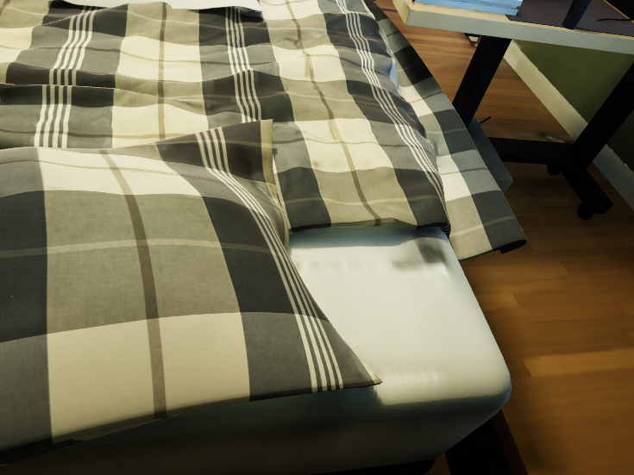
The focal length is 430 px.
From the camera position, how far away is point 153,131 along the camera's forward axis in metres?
0.689

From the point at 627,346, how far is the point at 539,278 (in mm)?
322

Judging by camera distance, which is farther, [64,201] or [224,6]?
[224,6]

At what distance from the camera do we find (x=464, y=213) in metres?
0.869

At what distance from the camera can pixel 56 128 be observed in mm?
642

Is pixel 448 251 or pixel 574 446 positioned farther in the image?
pixel 574 446

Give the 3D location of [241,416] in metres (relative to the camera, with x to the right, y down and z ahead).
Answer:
(-0.082, 0.197, 0.479)

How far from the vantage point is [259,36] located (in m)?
1.000

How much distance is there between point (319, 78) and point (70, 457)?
79.1 cm

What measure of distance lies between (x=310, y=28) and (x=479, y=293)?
37.56 inches

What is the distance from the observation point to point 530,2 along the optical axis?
1179 mm

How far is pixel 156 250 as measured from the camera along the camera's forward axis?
1.274ft

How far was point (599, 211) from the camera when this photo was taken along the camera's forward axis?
1.679 metres

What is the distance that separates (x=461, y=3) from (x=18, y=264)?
3.573 ft

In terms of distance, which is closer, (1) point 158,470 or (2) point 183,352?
(2) point 183,352

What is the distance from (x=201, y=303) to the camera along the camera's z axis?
0.372 meters

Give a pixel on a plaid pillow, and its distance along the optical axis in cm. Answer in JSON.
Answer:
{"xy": [176, 310], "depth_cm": 35.9}

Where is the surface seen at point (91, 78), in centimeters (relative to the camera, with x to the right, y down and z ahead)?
(-39.1, -27.5, 75.0)
